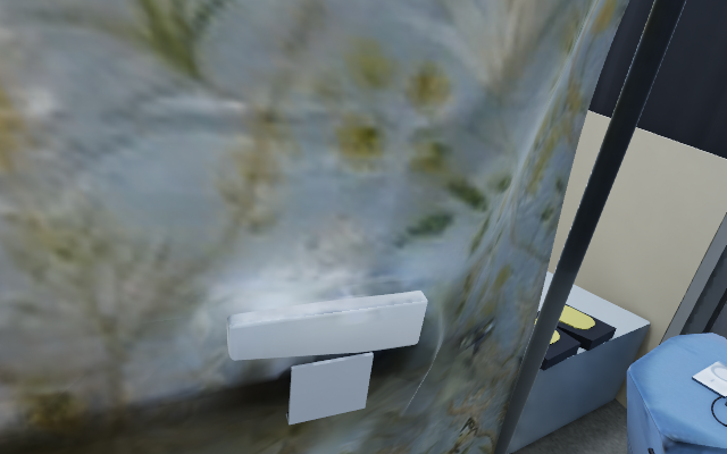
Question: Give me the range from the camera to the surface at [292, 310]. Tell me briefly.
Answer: 31.7 cm.

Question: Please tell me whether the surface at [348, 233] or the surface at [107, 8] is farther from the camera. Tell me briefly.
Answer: the surface at [348, 233]

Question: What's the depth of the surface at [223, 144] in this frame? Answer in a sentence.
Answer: It's roughly 27.3 cm from the lens.

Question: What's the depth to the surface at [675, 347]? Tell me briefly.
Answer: Maybe 113.5 cm.

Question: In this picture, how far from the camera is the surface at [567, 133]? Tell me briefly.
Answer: Looks like 46.1 cm.

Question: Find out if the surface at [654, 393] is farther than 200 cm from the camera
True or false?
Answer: false

